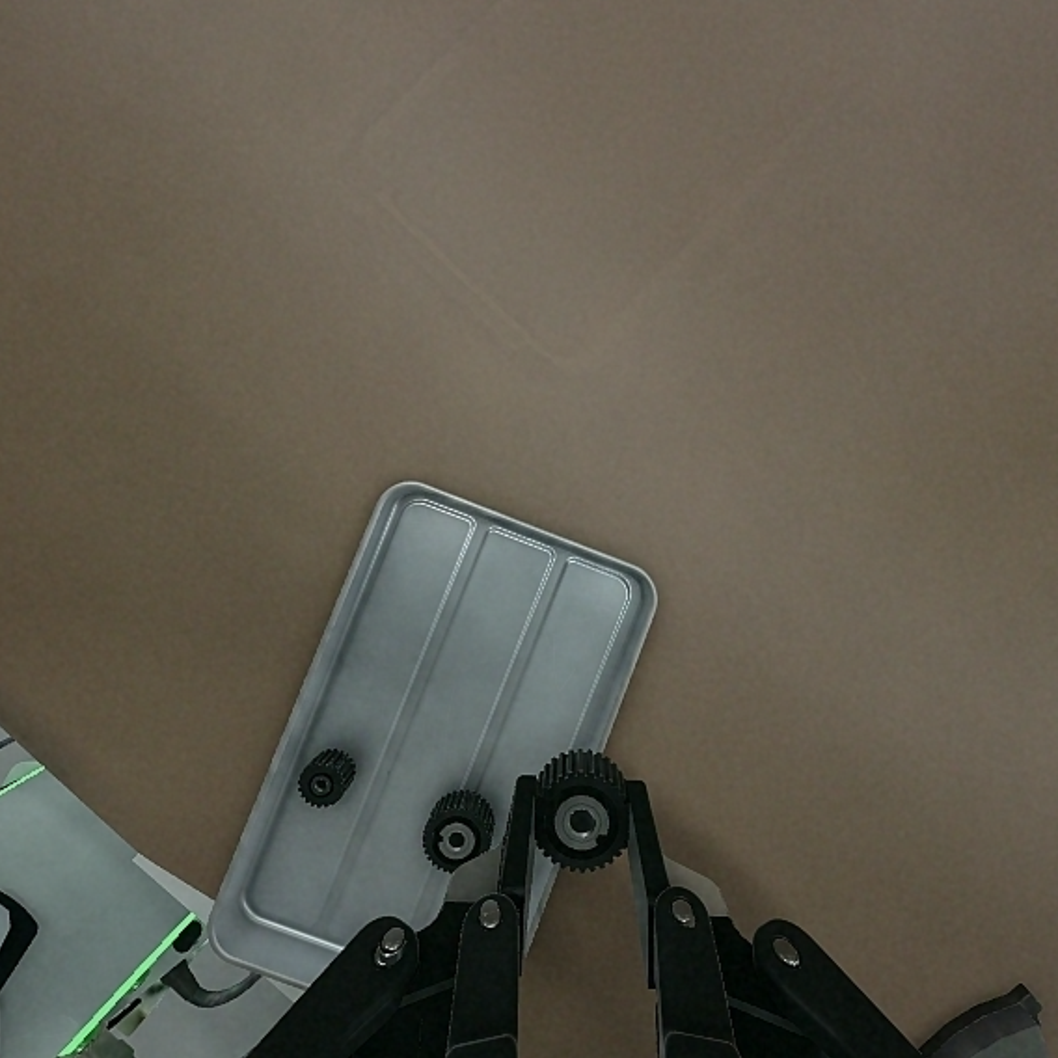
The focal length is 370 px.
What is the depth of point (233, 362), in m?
0.186
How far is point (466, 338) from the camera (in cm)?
18.8
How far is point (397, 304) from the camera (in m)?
0.187
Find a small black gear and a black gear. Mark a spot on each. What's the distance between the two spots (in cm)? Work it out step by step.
Small black gear: at (338, 777), depth ≈ 17.3 cm
Black gear: at (457, 839), depth ≈ 17.8 cm
Offset across the image ≈ 6.4 cm
Depth offset = 17.8 - 17.3 = 0.5 cm
Straight-line distance = sqrt(offset across the image^2 + depth offset^2) = sqrt(6.4^2 + 0.5^2) = 6.4 cm
